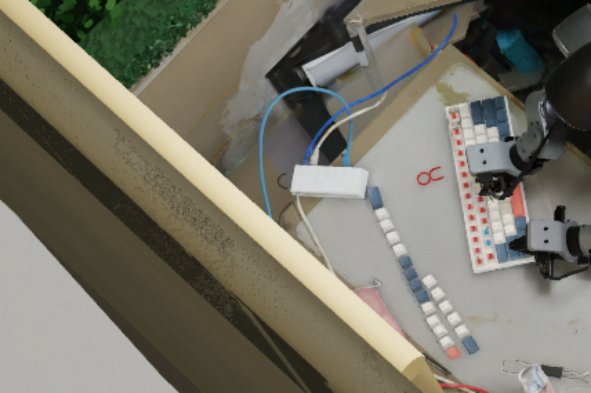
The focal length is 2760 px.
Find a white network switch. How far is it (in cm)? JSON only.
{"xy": [301, 185], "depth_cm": 457.5}
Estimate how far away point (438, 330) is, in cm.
443.1
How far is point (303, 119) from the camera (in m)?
5.018
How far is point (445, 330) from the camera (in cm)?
443.4
